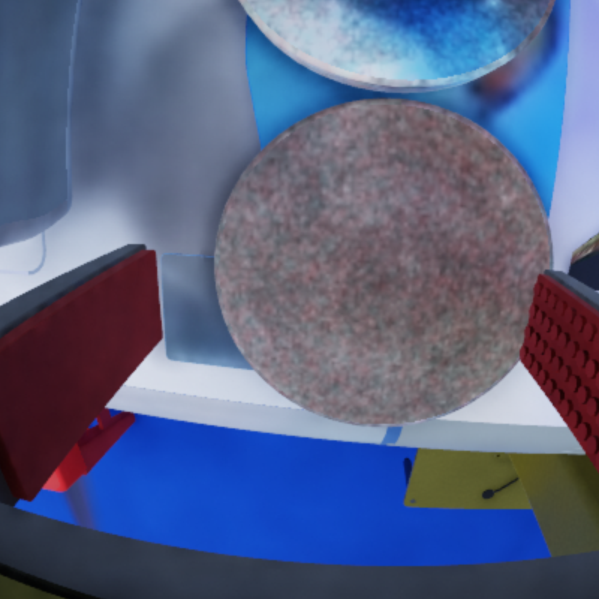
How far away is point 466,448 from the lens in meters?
0.262

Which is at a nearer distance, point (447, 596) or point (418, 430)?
point (447, 596)

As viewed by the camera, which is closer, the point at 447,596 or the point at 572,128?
the point at 447,596

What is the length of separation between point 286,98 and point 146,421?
118.7 cm

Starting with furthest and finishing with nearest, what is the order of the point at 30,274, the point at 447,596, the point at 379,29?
the point at 30,274
the point at 379,29
the point at 447,596

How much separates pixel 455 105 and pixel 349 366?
137 mm

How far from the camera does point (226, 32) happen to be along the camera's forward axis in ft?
0.610

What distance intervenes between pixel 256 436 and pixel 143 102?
1.080 m

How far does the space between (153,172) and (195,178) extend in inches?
0.93

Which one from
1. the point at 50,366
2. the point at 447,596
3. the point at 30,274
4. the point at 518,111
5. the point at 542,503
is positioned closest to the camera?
the point at 447,596

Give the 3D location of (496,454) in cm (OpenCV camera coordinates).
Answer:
(39.4, 30.7, 77.5)

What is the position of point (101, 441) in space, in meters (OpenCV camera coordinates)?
(-0.522, 0.359, 1.019)

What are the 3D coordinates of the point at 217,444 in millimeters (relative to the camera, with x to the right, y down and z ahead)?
(-238, 411, 1193)

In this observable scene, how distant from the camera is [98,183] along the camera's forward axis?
218 millimetres

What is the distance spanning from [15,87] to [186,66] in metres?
0.084

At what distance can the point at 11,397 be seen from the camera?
0.151ft

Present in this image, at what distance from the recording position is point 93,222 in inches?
8.88

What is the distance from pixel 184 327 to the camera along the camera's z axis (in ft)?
0.785

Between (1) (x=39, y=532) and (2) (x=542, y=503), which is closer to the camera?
(1) (x=39, y=532)

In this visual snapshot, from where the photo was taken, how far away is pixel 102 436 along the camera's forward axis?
3.373 feet

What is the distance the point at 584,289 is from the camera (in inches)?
2.87

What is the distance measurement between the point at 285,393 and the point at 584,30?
9.78 inches

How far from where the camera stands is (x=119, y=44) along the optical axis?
0.192 metres
